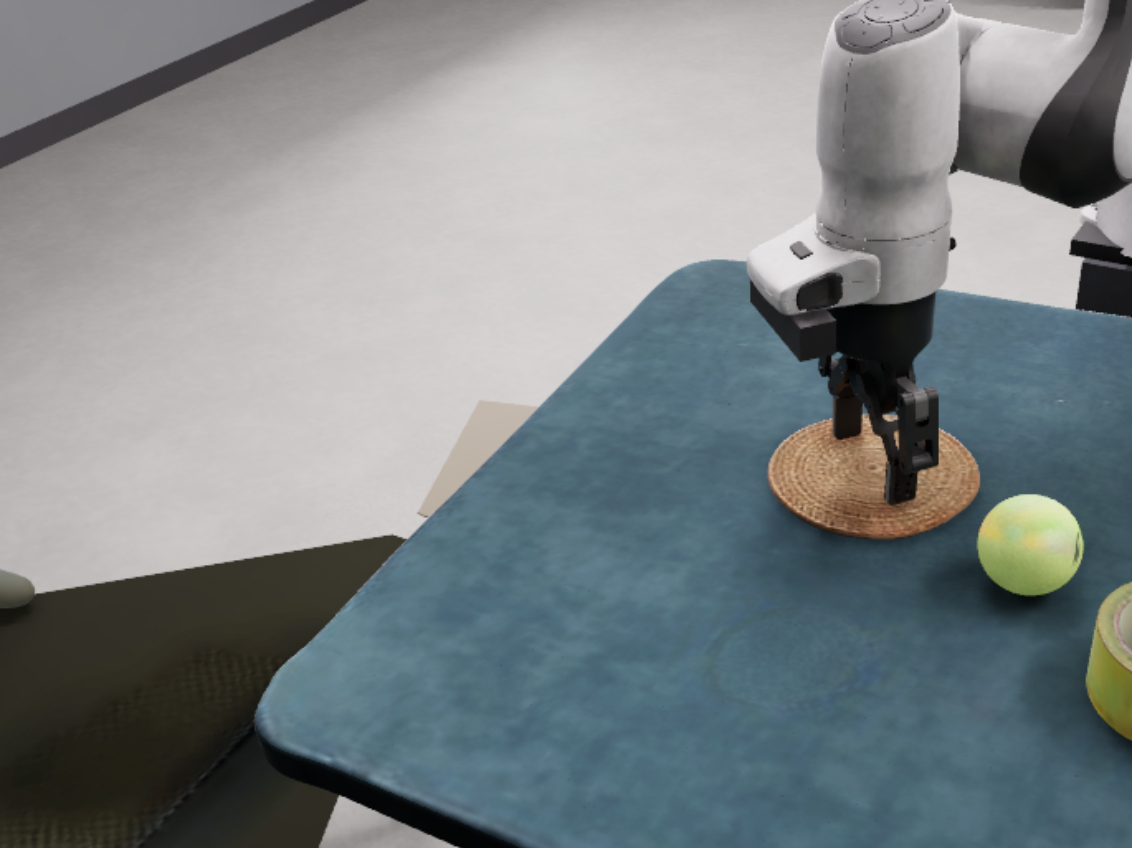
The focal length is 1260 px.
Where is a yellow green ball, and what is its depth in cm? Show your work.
Pixel: (1020, 549)
Edge pixels: (978, 544), (1083, 544)
Apparent size = 1083 - 978 = 105 px
Real size: about 6.4 cm
Distance = focal length * real size / apparent size = 1260 * 6.4 / 105 = 76.8 cm
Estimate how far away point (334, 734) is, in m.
0.780
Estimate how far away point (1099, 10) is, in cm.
74.2
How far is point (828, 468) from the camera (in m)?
0.954
